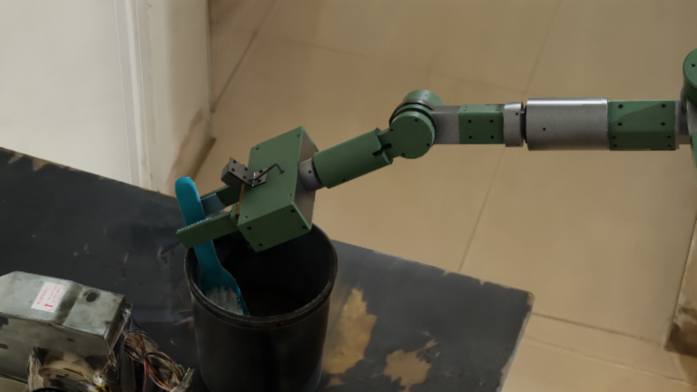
Please report the distance between the lens and the surface at (x=85, y=19). Tell me briefly. -> I'd estimate 9.5 ft.
Tell which is farther away: the surface at (x=393, y=135) or the surface at (x=543, y=245). Tell me briefly. -> I think the surface at (x=543, y=245).
How far away from the viewer does the surface at (x=201, y=14) sit? Tell me briefly. -> I'd say 11.1 ft.
In the actual world, the surface at (x=393, y=135) is how far from the surface at (x=85, y=19)? Tell me briefly. -> It comes to 3.4 ft.
Which one is closer up, the surface at (x=279, y=117) or the surface at (x=338, y=359)? Tell me briefly. -> Looks like the surface at (x=338, y=359).
